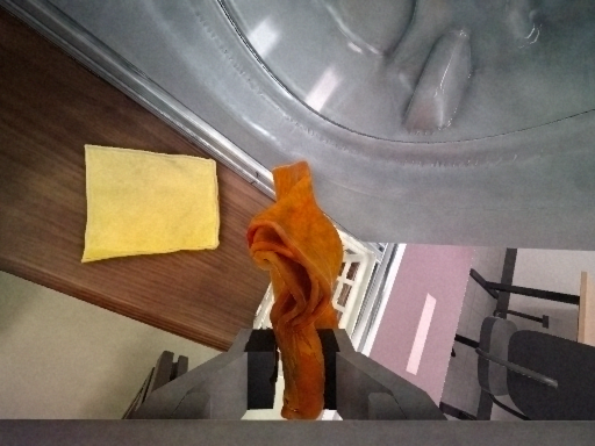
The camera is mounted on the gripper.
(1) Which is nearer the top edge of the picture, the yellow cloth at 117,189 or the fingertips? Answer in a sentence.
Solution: The yellow cloth at 117,189 is closer to the top edge than the fingertips.
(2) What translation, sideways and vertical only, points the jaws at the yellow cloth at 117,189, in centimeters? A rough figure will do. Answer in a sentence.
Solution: Go 16 cm left and 8 cm up.
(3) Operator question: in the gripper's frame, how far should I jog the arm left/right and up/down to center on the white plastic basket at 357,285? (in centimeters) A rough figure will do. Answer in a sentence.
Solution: Move 7 cm right and 2 cm down.
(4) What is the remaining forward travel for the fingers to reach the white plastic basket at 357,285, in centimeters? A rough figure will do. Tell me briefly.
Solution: Around 15 cm forward.
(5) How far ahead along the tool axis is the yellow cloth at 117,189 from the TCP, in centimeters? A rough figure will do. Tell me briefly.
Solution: 9 cm or so.
